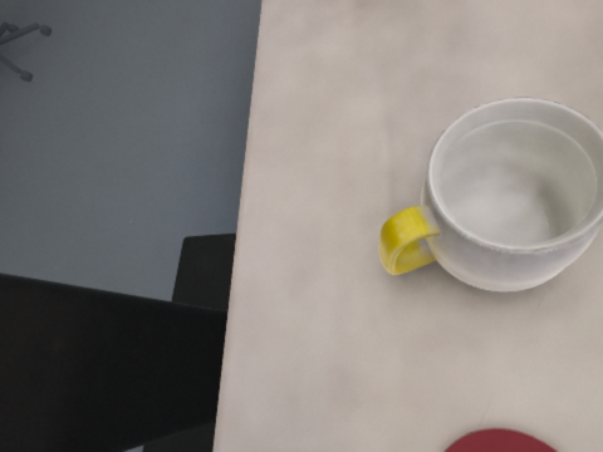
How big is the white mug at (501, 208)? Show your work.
Real span: about 10.4 cm
Opposite edges: (458, 279), (567, 105)
Span in pixels = sqrt((567 - 458)^2 + (279 - 105)^2) = 205 px
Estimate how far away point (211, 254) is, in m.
0.83
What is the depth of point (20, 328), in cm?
23.3
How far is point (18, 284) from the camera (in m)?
0.24
